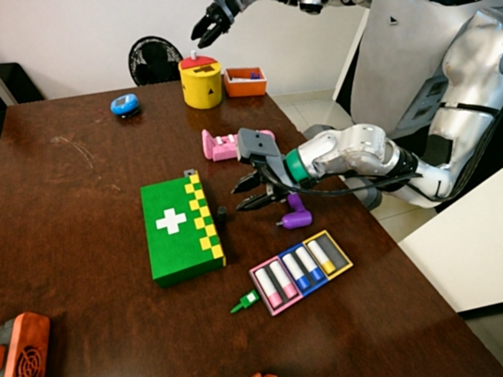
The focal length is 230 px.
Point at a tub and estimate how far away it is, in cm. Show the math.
Location: (253, 89)
Endpoints: (224, 82), (266, 80)
Apparent size = sqrt((266 - 224)^2 + (82 - 80)^2) = 42 px
Real size ≈ 14.2 cm
Depth = focal length * real size / apparent size = 230 * 14.2 / 42 = 77.8 cm
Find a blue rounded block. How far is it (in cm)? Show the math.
Location: (125, 110)
Endpoints: (113, 112), (137, 100)
Apparent size = sqrt((137 - 113)^2 + (112 - 100)^2) = 27 px
Real size ≈ 7.3 cm
Depth = focal length * real size / apparent size = 230 * 7.3 / 27 = 62.2 cm
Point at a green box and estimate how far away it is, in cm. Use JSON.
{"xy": [186, 239], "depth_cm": 38.8}
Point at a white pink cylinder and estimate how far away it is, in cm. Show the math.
Location: (282, 276)
Endpoints: (273, 262), (293, 295)
Apparent size = sqrt((293 - 273)^2 + (295 - 262)^2) = 39 px
Real size ≈ 6.3 cm
Depth = focal length * real size / apparent size = 230 * 6.3 / 39 = 37.2 cm
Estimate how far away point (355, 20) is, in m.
1.683
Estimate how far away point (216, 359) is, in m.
0.339
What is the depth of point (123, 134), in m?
0.607
